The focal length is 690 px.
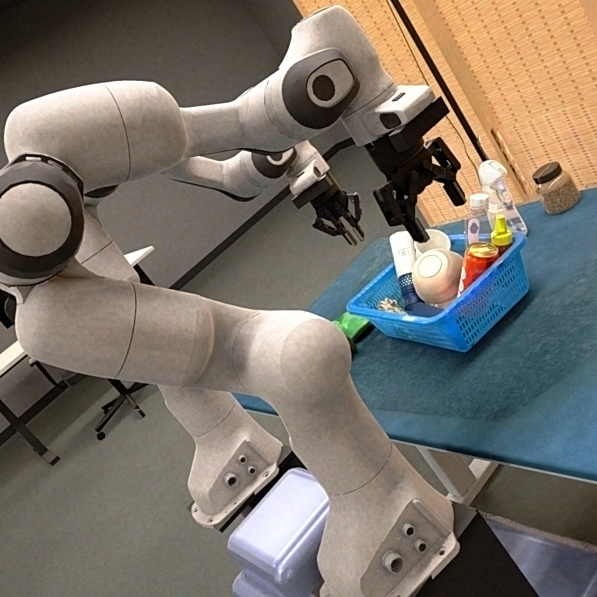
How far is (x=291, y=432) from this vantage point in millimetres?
834

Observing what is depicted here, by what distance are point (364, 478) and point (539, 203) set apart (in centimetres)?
100.6

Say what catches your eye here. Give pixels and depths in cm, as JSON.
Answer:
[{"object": "blue basket", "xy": [447, 336], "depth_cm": 124.8}, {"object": "clear jar", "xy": [552, 195], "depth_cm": 149.6}]

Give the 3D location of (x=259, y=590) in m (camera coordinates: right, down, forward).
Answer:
(-0.065, 0.480, 1.137)

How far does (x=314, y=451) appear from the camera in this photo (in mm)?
851

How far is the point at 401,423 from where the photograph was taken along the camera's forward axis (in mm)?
1205

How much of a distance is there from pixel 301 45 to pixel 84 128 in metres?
0.313

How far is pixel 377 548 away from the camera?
0.864 m

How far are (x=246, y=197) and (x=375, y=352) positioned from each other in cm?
44.4

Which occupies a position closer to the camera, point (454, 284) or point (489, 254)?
point (489, 254)

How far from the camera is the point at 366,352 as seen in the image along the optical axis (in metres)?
1.523

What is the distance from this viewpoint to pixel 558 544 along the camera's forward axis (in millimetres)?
1255

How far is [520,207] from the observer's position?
1.670 metres

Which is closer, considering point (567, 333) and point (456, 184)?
point (456, 184)

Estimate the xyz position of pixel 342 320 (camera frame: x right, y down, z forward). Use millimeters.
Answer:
(106, 52, 1659)

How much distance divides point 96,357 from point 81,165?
19.9 centimetres

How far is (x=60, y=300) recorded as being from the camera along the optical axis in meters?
0.699
